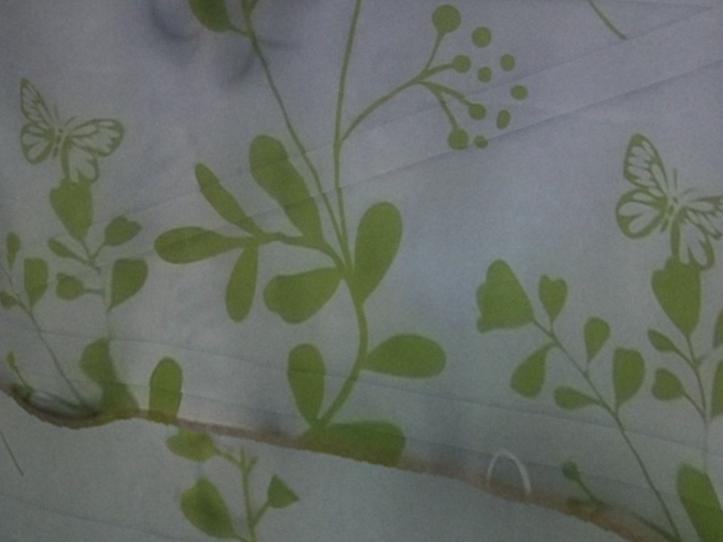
Are the camera and the spot at pixel column 152, row 409 separated by more than 3 m?

no

How far do you reckon the spot at pixel column 239, row 67 is from the spot at pixel column 106, row 109? Measure in m.

0.16 m

Need depth of the spot at pixel column 590, row 524 from the camera. Measure in m.

1.36 m

What's the distance from my viewpoint to the spot at pixel column 589, row 418? Measure in m.

1.36 m

What's the camera depth reading for the spot at pixel column 106, row 109? Measure in m.

1.56 m

